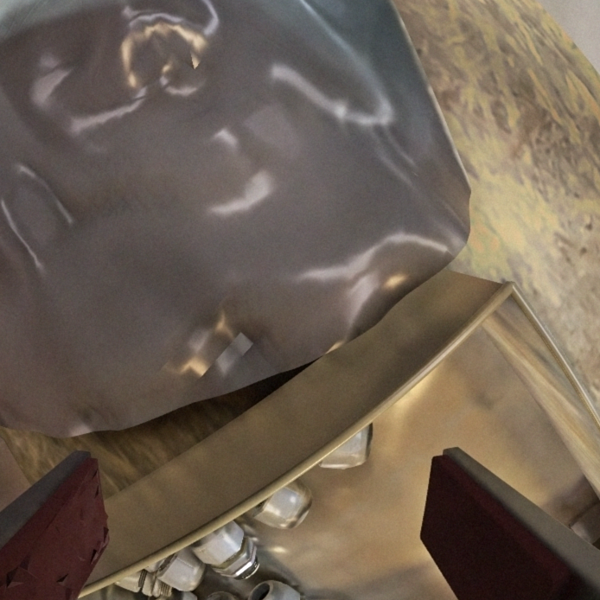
(1) Need depth of the crumpled grey sheet at (232, 228) from the camera. [centimetres] No need to be exact.
Solution: 17
(2) Depth reading at the surface at (410, 46) in centimetres? No need to be exact.
Solution: 18
(3) Of the two, the surface at (521, 553) and the surface at (510, 336), which is closest to the camera?
Solution: surface at (521, 553)
(4) Which is further into the scene, the surface at (142, 436) or the surface at (313, 176)?
Solution: surface at (142, 436)
(5) Estimate the real-world distance between the crumpled grey sheet at (232, 228) and the surface at (383, 144). [centimetres] No need to be exact.
Solution: 8
(6) If I'm looking through this camera, how far away is the surface at (458, 289) in centimetres? No need to be exact.
Solution: 16
(7) Compute the depth of the surface at (383, 144) in camera coordinates. [centimetres] No need to be exact.
Solution: 18
